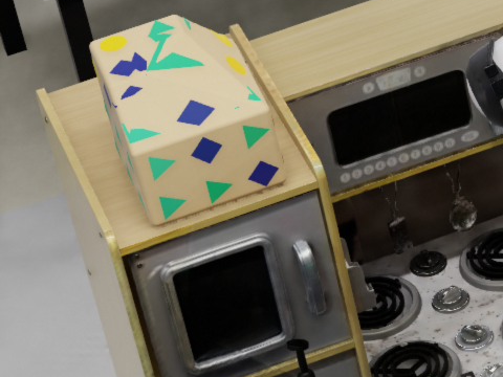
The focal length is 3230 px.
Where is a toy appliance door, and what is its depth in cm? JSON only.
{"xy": [208, 293], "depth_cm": 403.0}
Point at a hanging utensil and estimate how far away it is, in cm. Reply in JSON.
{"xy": [463, 208], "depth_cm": 451.4}
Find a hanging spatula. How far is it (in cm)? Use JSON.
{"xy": [392, 224], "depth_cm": 447.9}
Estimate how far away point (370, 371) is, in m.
4.360
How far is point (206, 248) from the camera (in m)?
3.995
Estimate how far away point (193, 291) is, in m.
4.021
